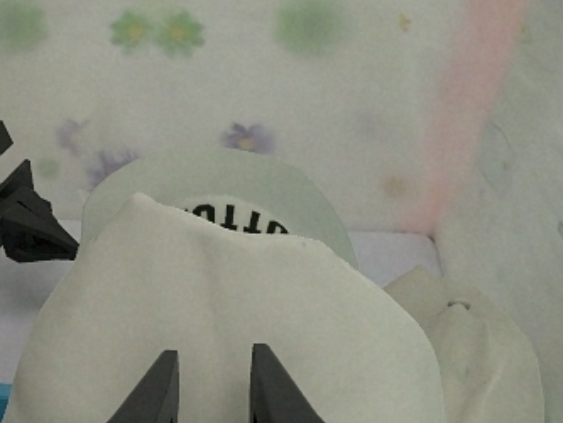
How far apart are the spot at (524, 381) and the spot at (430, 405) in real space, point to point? It's about 6.7 inches.
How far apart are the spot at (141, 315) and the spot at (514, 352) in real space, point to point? It's about 9.2 inches.
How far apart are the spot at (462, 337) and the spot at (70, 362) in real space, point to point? It's about 9.1 inches.
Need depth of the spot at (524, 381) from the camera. The depth is 10.7 inches.
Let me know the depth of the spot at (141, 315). Somewhere near 5.0 inches.
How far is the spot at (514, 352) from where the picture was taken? About 10.8 inches from the camera.
